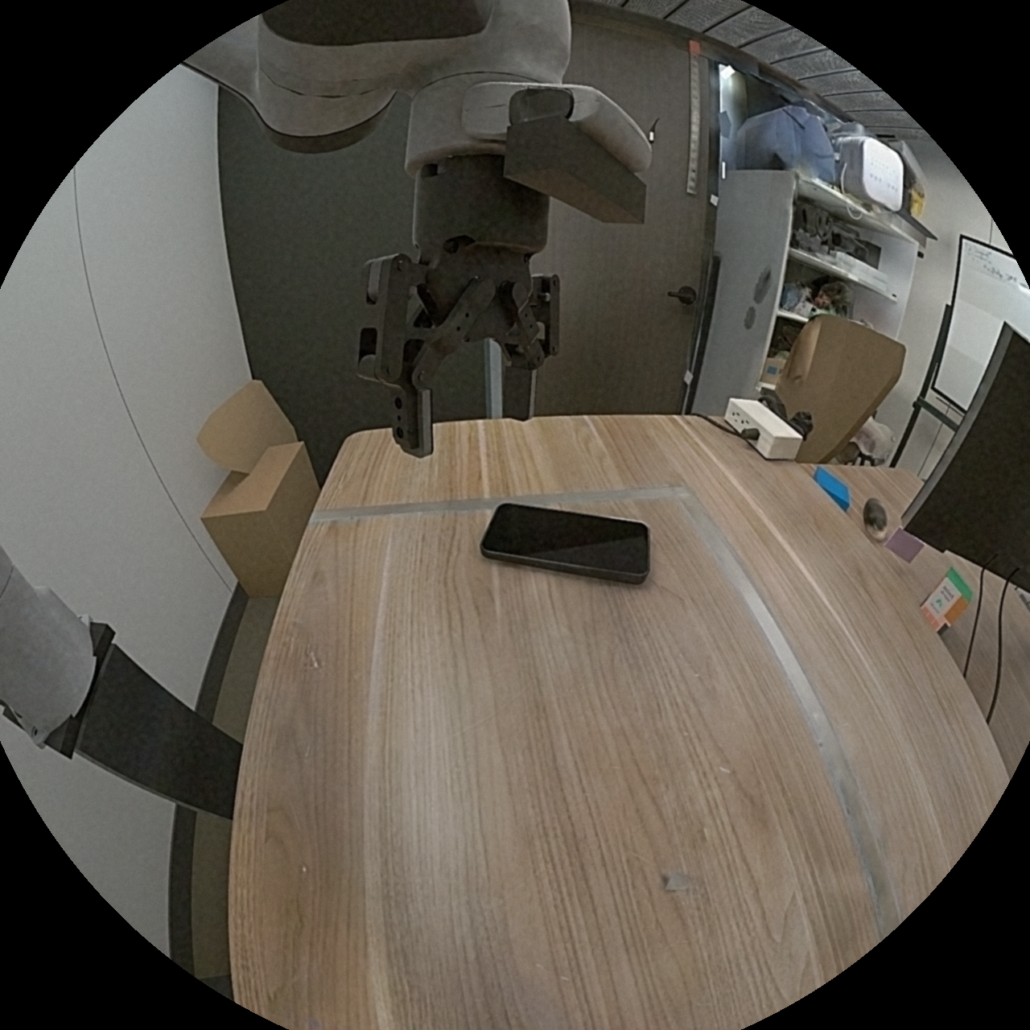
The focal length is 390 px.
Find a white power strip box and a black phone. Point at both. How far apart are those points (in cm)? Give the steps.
White power strip box: at (781, 441), depth: about 50.3 cm
Black phone: at (509, 533), depth: about 38.7 cm
Difference in the image plane: about 44.6 cm
Depth difference = 50.3 - 38.7 = 11.6 cm
Distance = sqrt(difference in the image plane^2 + depth difference^2) = sqrt(44.6^2 + 11.6^2) = 46.1 cm
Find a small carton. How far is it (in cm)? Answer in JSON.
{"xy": [942, 613], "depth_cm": 33.6}
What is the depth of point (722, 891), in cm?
13.8
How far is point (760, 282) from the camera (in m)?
1.169
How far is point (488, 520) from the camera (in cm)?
42.1
